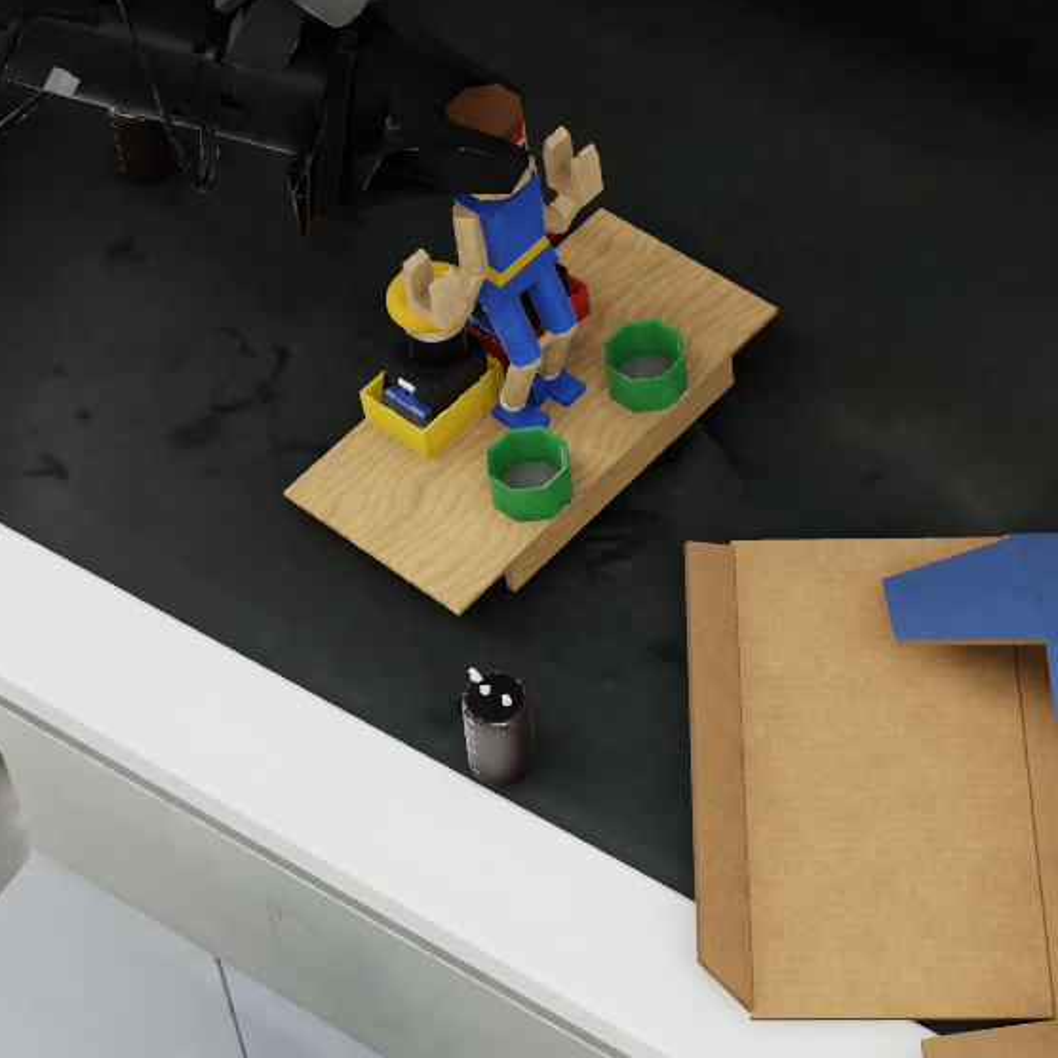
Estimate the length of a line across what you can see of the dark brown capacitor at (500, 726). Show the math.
Actual size ≈ 2.8 cm
Opposite edges: (464, 729), (532, 724)
Size in pixels = sqrt((532 - 464)^2 + (729 - 724)^2) = 68 px
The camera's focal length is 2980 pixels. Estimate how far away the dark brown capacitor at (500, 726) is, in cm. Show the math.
Distance = focal length * actual size / size in pixels = 2980 * 2.8 / 68 = 122.7 cm
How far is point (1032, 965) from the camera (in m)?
1.191
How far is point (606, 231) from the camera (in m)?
1.407
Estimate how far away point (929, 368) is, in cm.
138.4
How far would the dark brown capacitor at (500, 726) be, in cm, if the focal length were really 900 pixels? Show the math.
Distance = focal length * actual size / size in pixels = 900 * 2.8 / 68 = 37.1 cm
